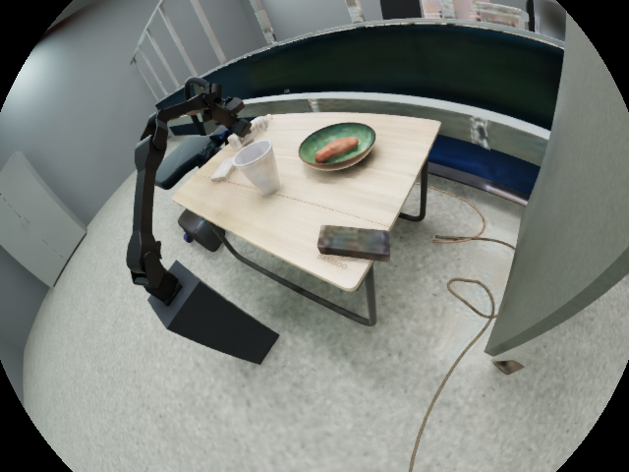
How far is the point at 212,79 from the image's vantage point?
1648 millimetres

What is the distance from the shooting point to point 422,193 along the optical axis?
2.538 ft

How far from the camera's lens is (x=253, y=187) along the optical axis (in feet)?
2.057

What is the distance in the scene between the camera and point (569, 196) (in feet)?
0.776

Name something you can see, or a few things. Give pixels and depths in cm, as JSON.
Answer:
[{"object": "bottle", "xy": [259, 123], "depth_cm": 83.9}, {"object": "rectangular block", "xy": [226, 165], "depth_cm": 73.4}, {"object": "dark oblong block", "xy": [351, 243], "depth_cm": 38.6}]

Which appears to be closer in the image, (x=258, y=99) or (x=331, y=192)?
(x=331, y=192)

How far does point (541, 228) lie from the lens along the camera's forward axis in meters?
0.369

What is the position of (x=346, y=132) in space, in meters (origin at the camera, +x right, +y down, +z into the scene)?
(0.092, -0.300, 0.624)

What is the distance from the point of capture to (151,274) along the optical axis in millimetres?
396

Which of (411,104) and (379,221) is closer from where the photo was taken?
(379,221)

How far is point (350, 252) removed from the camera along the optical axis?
38.3 cm

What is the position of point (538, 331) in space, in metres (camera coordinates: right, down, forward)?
(0.407, 0.174, 0.257)

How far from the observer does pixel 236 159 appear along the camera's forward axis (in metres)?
0.521

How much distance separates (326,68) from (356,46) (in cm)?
23.9

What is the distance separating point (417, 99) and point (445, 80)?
182 millimetres

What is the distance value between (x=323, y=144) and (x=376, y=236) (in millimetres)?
374

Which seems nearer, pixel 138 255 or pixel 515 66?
pixel 138 255

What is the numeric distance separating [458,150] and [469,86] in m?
0.351
